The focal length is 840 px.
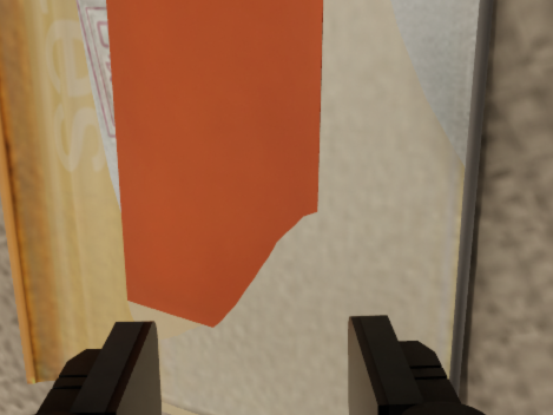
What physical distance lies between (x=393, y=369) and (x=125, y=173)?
5.72 inches

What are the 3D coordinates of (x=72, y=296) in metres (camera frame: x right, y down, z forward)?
(-0.068, 0.030, 0.280)

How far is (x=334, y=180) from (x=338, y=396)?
0.064m

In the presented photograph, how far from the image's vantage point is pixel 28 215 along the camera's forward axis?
0.886 ft

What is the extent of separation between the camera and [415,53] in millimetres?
196

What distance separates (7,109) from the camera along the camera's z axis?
25.6 centimetres

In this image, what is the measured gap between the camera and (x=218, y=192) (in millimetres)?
238

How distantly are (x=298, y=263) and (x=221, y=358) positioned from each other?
0.047 metres

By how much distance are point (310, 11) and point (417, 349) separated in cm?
9.6

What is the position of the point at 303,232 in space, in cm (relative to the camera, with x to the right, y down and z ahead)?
(0.7, 0.7, 22.8)

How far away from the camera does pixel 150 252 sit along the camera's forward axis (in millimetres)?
260

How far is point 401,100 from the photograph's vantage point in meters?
0.202

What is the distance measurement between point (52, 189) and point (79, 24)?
5.5 cm

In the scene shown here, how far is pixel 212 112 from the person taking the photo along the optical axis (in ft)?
0.753

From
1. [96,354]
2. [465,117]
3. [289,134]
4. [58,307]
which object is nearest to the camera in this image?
[96,354]

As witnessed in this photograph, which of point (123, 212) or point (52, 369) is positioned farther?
point (52, 369)

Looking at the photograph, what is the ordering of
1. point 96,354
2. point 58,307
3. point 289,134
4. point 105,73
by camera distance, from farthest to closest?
point 58,307, point 105,73, point 289,134, point 96,354

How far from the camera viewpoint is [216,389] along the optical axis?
0.264 metres

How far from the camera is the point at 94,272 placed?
0.273m

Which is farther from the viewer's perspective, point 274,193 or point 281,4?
point 274,193

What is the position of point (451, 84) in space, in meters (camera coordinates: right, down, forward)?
(0.041, -0.029, 0.194)

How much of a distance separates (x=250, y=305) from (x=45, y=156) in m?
0.080
